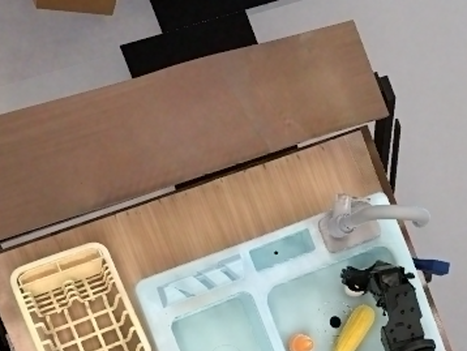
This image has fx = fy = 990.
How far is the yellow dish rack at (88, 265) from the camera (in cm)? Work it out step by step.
Physical size: about 13.2 cm
Opposite edges: (31, 336), (127, 297)
Size in pixels = sqrt((127 - 31)^2 + (336 - 297)^2) = 104 px
Distance = focal length * physical size / size in pixels = 990 * 13.2 / 104 = 125.7 cm
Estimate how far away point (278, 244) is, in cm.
141.9
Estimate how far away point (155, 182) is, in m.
1.334
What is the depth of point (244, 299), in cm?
139.4
